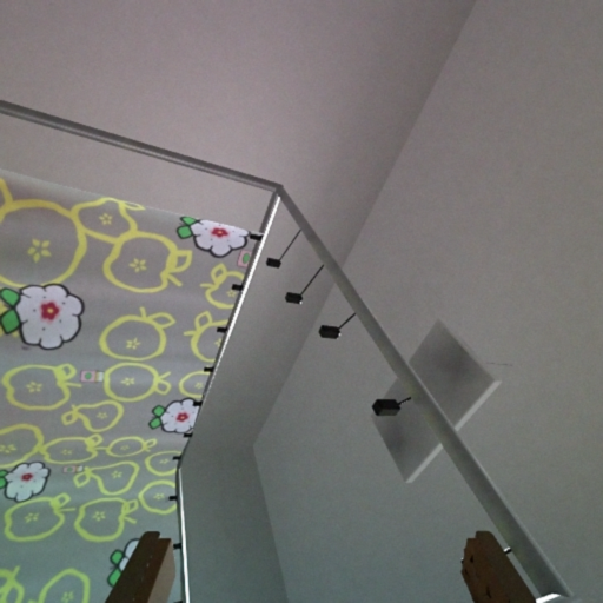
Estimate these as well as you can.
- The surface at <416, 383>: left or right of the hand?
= right
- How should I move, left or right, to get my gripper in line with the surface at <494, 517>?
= right
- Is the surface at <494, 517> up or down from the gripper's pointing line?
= down
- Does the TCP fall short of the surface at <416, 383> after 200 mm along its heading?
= yep
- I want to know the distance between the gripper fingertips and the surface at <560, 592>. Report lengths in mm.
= 288
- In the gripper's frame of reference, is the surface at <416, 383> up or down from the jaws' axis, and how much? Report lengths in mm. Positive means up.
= -112
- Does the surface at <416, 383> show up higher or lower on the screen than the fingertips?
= higher
